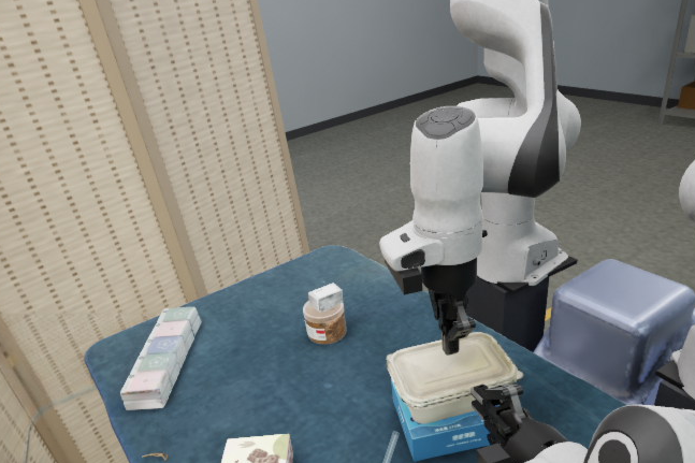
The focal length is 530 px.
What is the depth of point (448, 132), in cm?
59.2
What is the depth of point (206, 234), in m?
1.561
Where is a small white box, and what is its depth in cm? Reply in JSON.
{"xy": [321, 298], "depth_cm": 104.9}
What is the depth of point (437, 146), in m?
0.596
